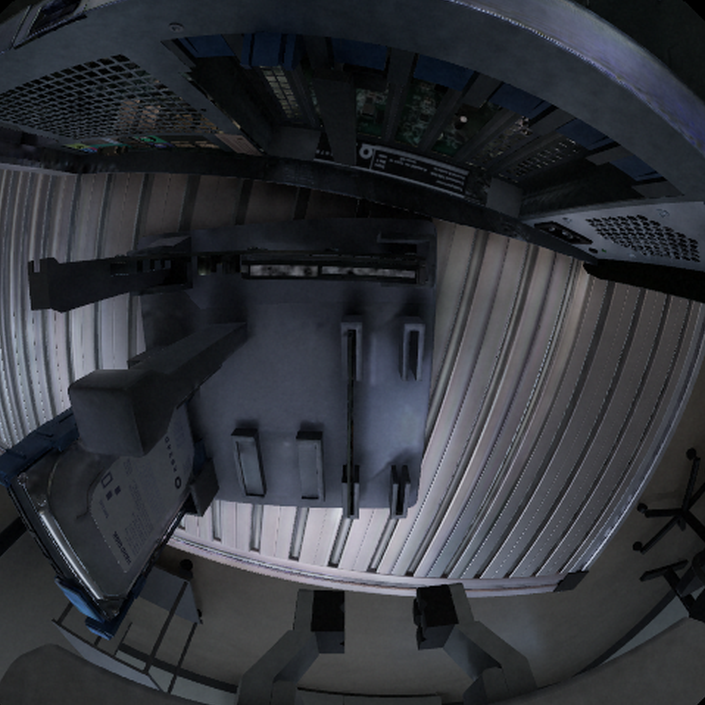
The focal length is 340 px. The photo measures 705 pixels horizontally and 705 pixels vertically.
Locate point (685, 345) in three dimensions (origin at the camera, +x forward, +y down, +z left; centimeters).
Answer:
(21.7, -0.9, -32.6)

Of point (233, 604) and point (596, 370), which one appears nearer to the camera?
point (596, 370)

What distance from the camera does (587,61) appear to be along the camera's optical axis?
3.3 centimetres

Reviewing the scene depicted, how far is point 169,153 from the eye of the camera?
0.173 m

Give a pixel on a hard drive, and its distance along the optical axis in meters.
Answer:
(102, 543), 0.113 meters

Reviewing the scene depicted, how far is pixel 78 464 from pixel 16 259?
0.902 feet

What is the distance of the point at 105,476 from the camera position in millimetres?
125

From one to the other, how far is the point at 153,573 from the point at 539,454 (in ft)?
5.498

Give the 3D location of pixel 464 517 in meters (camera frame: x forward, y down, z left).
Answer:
(0.268, 0.147, -0.101)

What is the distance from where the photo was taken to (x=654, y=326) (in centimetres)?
21.4

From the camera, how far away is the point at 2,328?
228mm

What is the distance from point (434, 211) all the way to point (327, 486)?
8.30 inches

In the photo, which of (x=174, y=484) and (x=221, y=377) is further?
(x=221, y=377)

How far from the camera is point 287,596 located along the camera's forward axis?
124.1 cm

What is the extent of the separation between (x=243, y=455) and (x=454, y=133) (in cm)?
25.9

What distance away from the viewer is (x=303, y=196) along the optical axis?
0.204 m

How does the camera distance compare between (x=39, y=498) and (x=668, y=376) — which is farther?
(x=668, y=376)

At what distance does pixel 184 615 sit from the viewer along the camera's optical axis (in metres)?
1.240
